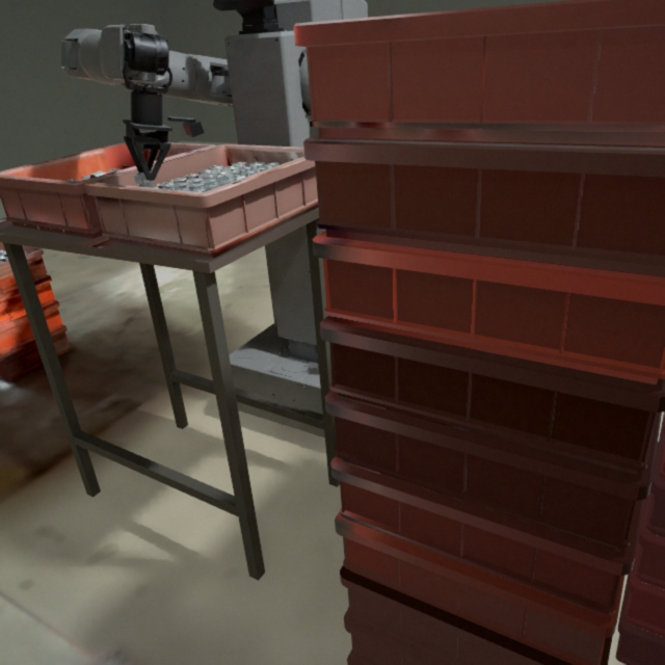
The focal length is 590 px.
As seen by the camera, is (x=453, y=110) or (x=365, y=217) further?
(x=365, y=217)

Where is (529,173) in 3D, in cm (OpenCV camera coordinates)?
(19.8, -16.0, 59.3)

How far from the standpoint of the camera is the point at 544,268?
0.614 meters

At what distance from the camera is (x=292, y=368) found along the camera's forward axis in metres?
1.892

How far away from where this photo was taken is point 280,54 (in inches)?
56.31

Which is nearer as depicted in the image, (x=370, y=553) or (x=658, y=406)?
(x=658, y=406)

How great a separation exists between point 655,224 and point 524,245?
122mm

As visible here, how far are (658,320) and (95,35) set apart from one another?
1.160 m

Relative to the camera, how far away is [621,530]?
0.720m

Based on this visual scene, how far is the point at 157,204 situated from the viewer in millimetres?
1103

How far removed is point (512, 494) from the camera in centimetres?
78.0

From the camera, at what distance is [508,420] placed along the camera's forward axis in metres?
0.734

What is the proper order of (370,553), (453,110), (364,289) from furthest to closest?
(370,553) > (364,289) > (453,110)

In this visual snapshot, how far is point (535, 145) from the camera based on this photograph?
57.4cm

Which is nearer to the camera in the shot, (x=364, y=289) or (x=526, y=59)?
(x=526, y=59)

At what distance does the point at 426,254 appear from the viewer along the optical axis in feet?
2.219

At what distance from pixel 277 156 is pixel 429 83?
844 millimetres

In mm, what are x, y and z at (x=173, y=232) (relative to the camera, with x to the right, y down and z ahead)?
(-301, -190, 1115)

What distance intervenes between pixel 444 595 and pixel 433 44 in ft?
2.591

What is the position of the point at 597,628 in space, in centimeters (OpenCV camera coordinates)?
(35.2, 39.2, 78.3)

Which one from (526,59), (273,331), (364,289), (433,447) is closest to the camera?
(526,59)

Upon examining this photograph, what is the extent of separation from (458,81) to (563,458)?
0.449m

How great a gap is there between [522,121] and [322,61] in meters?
0.231
